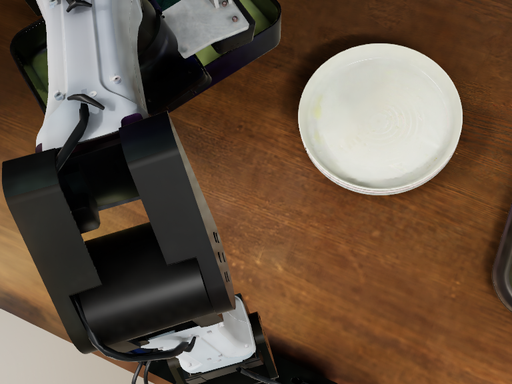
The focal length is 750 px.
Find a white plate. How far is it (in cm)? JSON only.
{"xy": [385, 125], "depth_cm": 86.7}
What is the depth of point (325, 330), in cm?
81.4
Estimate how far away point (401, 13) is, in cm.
93.5
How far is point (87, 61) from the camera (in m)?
0.430
